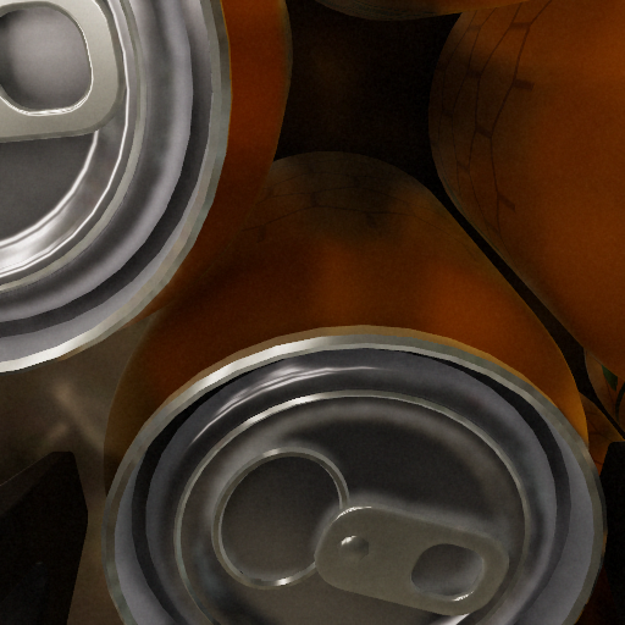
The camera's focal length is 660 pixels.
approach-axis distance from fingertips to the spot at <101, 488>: 6.3 cm.
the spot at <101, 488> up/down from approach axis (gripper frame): Down: 6.5 cm.
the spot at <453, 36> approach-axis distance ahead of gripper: 6.7 cm.
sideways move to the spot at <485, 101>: Right: 2.2 cm.
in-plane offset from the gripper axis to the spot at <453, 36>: Right: 2.4 cm and up: 5.1 cm.
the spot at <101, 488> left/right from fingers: Left: 6.2 cm.
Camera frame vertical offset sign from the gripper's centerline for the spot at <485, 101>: Up.
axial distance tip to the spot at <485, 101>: 2.8 cm.
